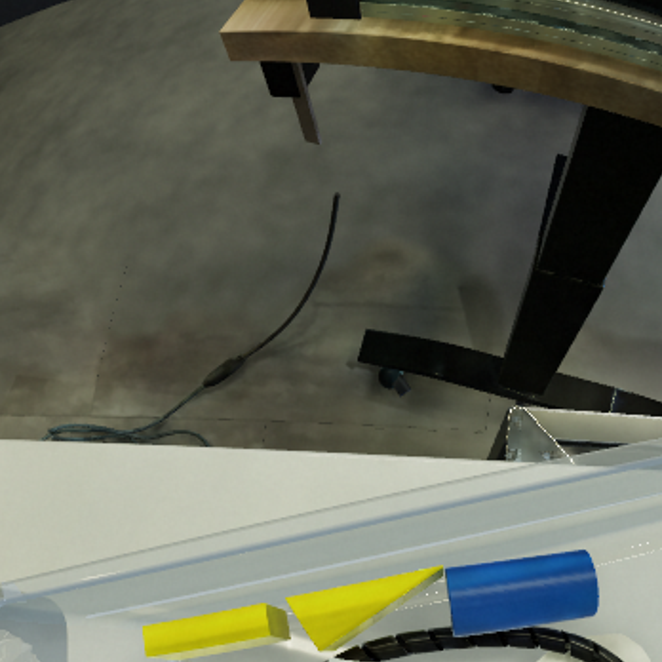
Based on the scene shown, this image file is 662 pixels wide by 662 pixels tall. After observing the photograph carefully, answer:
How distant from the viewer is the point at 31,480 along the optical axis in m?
0.290

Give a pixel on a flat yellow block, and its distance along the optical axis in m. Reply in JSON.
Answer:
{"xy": [267, 617], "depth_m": 0.205}

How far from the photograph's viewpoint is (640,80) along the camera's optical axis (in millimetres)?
312

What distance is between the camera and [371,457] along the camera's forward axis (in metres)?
0.257

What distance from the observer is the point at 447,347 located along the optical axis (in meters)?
1.045

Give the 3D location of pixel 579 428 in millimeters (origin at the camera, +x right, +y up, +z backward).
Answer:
(138, -52, -293)

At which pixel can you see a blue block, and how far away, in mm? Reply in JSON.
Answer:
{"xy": [527, 579], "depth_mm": 191}

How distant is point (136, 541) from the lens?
264mm

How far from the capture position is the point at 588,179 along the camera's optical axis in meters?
0.460

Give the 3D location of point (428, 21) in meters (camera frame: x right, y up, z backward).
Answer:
(0.053, 0.218, -0.358)

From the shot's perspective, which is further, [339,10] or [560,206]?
[560,206]

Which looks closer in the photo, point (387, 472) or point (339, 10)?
point (387, 472)

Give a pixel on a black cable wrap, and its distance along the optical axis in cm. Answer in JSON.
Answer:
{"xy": [419, 638], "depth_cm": 20.7}

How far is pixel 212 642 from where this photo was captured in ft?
0.668

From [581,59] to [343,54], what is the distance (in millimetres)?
162

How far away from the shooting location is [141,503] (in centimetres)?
27.1

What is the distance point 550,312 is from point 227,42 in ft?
1.662

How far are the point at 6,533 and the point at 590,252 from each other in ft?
1.859

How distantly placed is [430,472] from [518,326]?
0.560 m

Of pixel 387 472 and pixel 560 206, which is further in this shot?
pixel 560 206
